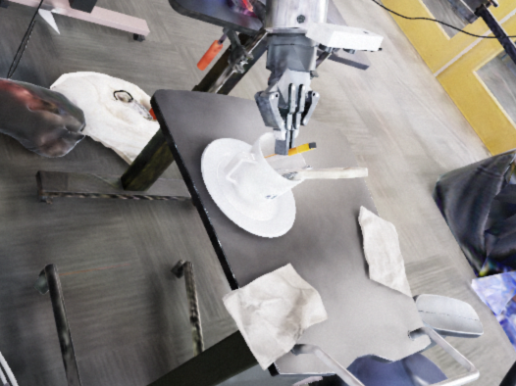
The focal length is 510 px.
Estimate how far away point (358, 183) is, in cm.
106.1
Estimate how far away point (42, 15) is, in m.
1.909
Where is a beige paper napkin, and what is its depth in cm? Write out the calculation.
Position in the image: (283, 303)
Edge pixels: (259, 278), (296, 341)
Apparent size = sqrt((296 - 259)^2 + (341 - 278)^2) = 73 px
True size ≈ 10.0 cm
Depth = focal length * true size / apparent size = 510 * 10.0 / 73 = 69.9 cm
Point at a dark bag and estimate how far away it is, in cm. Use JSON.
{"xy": [3, 108], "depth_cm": 145.2}
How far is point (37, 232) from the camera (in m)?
1.405
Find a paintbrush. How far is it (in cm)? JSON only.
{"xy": [343, 171], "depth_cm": 71.6}
